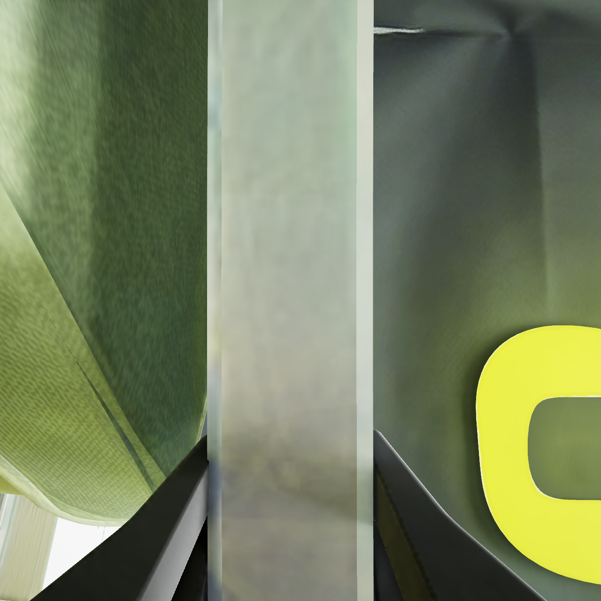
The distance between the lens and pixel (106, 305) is 135 millimeters.
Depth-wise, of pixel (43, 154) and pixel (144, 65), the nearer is pixel (43, 154).
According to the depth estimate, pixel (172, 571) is 74 millimeters from the camera.
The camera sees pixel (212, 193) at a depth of 97 millimeters.
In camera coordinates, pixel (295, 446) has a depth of 93 millimeters.
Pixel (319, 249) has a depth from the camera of 92 millimeters.
